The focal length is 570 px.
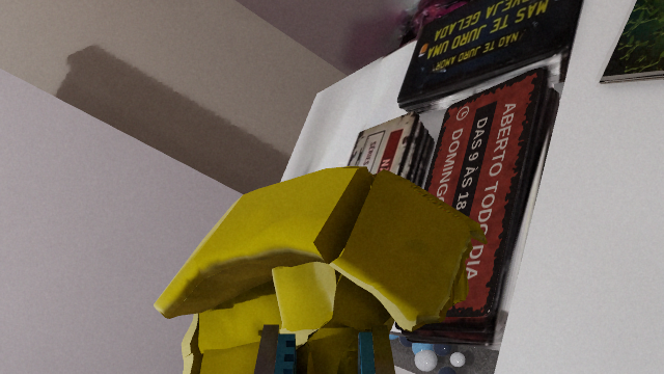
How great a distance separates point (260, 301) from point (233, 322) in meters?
0.013

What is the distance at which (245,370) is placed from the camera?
0.164m

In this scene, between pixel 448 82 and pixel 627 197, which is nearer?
pixel 627 197

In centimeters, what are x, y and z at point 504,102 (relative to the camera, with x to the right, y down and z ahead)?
(20.6, -10.1, 68.2)

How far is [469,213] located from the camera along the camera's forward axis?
63.9cm

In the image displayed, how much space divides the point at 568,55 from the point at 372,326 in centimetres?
59.9

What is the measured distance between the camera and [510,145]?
2.081 feet

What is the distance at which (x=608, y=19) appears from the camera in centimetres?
60.7

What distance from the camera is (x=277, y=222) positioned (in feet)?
0.448

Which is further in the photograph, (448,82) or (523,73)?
(448,82)

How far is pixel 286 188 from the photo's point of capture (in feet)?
0.493

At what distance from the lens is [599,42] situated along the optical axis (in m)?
0.602

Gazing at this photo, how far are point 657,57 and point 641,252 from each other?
0.607ft

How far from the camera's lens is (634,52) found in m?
0.538

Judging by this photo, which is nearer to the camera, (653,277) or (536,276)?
(653,277)

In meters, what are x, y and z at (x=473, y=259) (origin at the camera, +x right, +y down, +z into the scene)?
(0.148, 0.075, 0.598)

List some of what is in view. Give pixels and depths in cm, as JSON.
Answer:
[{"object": "thin rectangular panel", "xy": [631, 83], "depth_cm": 53.5}, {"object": "signs", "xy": [550, 94], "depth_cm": 64.8}]

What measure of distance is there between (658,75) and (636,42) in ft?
0.171
